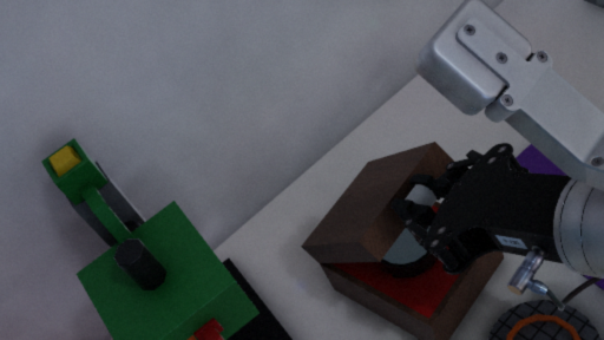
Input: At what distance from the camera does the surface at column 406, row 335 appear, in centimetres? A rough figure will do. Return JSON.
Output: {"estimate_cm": 62}
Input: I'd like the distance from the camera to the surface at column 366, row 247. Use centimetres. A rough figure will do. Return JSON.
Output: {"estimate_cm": 53}
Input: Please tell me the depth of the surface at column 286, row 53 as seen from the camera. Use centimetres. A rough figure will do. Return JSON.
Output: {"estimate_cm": 66}
